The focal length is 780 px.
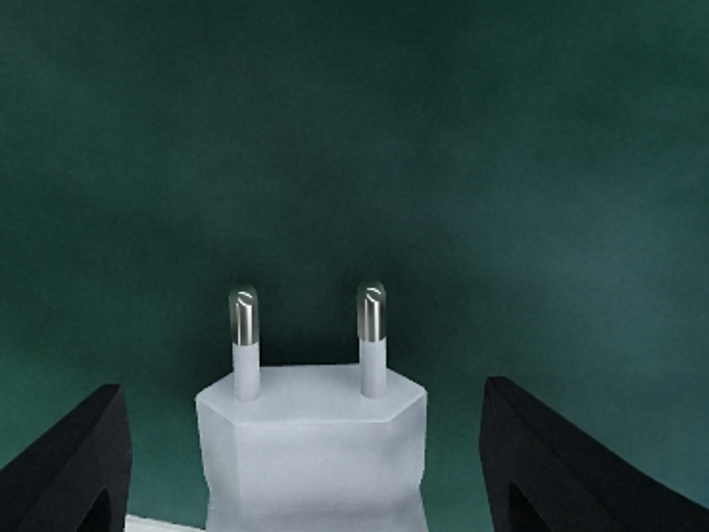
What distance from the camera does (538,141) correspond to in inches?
3.70

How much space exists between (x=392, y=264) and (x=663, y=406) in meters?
0.066

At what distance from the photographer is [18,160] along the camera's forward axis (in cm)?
8.9

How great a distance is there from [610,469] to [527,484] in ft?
0.051

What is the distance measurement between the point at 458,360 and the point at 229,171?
0.056 m

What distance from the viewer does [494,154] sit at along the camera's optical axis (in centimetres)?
9.5

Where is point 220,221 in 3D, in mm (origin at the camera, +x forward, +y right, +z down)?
(101, -18, -6)

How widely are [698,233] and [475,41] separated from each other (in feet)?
0.153

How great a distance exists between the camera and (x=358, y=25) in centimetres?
7.9

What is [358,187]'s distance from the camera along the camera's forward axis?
9.8 cm

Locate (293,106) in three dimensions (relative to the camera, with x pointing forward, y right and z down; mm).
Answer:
(87, -7, -18)

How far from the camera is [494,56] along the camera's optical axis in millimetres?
84

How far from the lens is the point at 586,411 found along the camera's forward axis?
14.8cm

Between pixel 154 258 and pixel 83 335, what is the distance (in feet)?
0.076

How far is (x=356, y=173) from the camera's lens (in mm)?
96

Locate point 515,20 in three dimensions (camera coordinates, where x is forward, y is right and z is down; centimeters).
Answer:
(8.0, 1.6, -2.5)

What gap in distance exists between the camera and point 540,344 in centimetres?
12.9

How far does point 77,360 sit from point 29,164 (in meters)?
0.045
